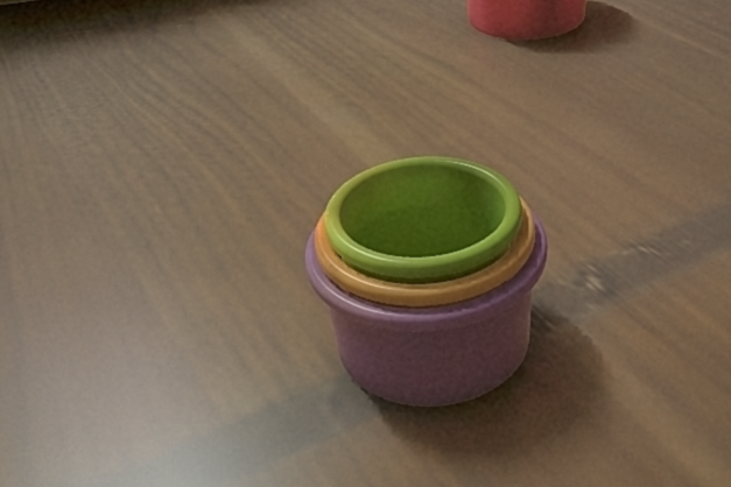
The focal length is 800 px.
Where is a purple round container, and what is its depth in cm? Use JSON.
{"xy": [471, 355], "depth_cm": 20.1}
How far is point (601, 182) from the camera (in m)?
0.290
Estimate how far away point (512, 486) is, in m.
0.192
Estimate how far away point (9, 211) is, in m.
0.295
